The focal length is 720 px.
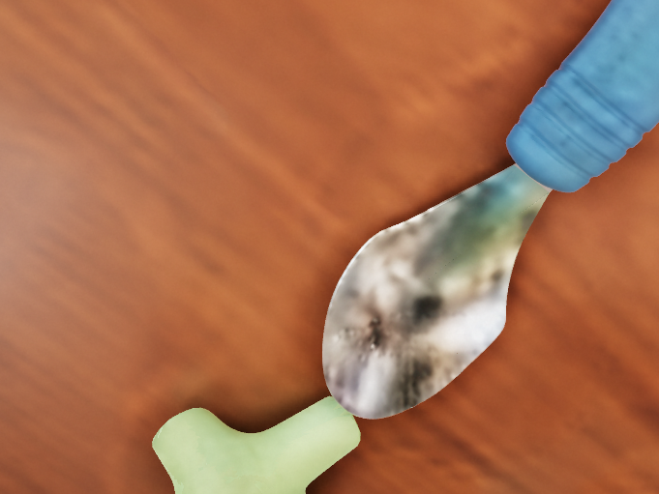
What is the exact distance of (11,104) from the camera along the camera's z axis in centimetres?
13.2

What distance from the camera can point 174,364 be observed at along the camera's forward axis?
14.7cm

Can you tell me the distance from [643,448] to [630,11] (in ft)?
0.300

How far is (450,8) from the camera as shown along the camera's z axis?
131 millimetres

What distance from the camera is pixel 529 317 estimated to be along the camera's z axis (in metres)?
0.148

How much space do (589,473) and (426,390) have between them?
4.6 cm

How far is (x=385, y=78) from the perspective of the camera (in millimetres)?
134

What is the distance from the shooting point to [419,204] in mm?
140

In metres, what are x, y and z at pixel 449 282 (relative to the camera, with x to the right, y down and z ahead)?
(0.023, 0.007, 0.143)

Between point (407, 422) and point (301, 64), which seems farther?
point (407, 422)

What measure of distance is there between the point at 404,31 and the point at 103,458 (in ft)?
0.349

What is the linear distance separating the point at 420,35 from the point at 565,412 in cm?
8.3

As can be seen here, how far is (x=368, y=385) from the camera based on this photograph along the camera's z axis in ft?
0.457

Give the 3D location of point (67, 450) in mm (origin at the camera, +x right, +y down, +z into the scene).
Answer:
(-56, 43, 151)

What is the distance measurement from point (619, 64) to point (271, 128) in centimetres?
6.0

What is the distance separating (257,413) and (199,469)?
2.1 centimetres

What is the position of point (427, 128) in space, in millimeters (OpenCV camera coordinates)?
(18, -22, 136)

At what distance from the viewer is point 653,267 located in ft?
0.479

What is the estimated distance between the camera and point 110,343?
0.145m
